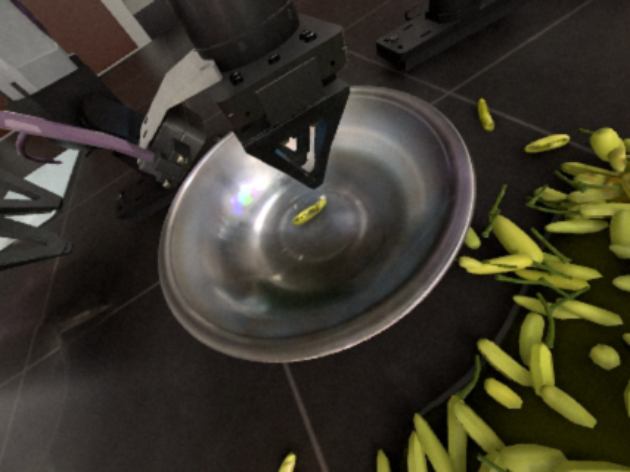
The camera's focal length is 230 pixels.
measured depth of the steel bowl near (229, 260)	24.5 centimeters
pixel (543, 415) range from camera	12.0 centimeters
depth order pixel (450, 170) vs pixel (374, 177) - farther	Pixel (374, 177)
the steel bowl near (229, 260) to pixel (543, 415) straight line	25.5 centimeters
